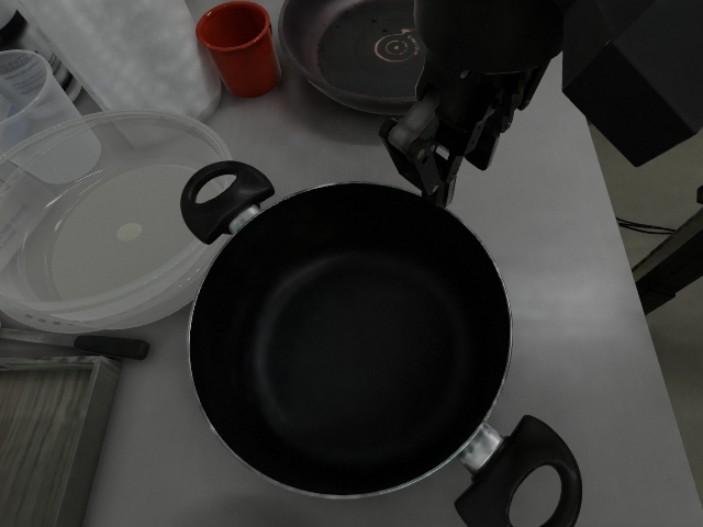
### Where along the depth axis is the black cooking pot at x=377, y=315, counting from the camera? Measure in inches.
approx. 16.6 in

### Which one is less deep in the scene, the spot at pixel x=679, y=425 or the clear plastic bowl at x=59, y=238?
the clear plastic bowl at x=59, y=238

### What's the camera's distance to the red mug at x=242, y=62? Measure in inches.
approx. 20.6 in

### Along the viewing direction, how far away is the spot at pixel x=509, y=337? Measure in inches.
approx. 11.7 in

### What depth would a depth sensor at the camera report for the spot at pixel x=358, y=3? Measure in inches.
approx. 24.8 in

